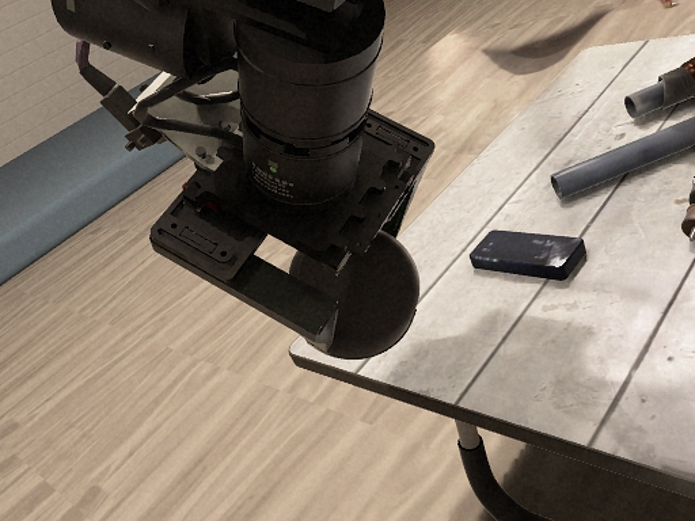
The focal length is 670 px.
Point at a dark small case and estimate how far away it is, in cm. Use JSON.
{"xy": [501, 247], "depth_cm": 55.0}
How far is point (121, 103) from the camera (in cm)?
34.7
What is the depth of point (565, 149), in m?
0.675
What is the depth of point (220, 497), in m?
0.882
